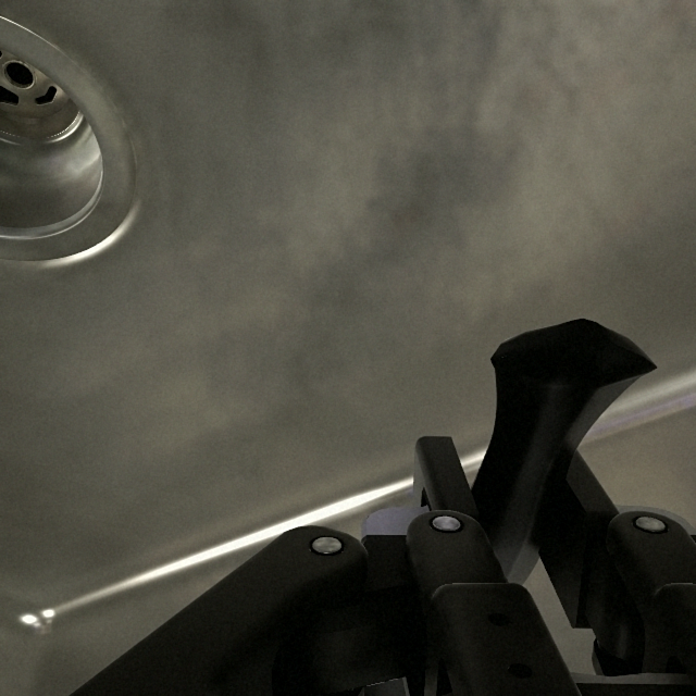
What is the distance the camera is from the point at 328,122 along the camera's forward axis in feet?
0.910

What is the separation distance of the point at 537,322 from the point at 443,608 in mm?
266

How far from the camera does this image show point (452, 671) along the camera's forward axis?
0.088 m

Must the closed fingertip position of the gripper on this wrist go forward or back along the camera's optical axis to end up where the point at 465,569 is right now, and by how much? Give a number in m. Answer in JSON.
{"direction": "back", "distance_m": 0.059}

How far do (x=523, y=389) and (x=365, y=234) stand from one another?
20.7cm

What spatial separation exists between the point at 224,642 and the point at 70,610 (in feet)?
1.740

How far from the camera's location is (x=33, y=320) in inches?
14.12

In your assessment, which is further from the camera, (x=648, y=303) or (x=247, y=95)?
(x=648, y=303)

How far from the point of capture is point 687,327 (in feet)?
1.137

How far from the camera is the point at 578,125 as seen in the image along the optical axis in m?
0.274

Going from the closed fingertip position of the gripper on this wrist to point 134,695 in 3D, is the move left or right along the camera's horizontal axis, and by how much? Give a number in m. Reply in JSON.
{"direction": "left", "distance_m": 0.052}

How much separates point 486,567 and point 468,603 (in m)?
0.016

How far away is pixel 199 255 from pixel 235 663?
0.250m

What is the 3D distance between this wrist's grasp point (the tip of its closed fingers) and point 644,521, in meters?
0.049

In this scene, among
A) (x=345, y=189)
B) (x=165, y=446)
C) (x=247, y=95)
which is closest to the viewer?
(x=247, y=95)

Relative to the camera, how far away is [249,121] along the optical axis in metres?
0.278

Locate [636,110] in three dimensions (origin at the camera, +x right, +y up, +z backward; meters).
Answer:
(0.097, 0.080, -0.269)

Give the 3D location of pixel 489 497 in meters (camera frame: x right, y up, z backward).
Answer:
(0.025, -0.026, -0.142)

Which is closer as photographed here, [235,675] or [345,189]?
[235,675]

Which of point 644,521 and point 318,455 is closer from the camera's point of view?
point 644,521

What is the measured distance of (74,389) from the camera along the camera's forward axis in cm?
39.5

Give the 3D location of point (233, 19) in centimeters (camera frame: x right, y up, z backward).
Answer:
(-3.6, 10.2, -24.9)

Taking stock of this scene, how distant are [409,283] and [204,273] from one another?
0.280 feet

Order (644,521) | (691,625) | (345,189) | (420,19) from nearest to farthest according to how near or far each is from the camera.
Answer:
(691,625) < (644,521) < (420,19) < (345,189)

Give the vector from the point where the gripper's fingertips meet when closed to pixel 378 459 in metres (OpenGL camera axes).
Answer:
(-0.013, -0.032, -0.261)

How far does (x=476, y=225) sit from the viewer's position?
1.016 feet

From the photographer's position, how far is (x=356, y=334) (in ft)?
1.174
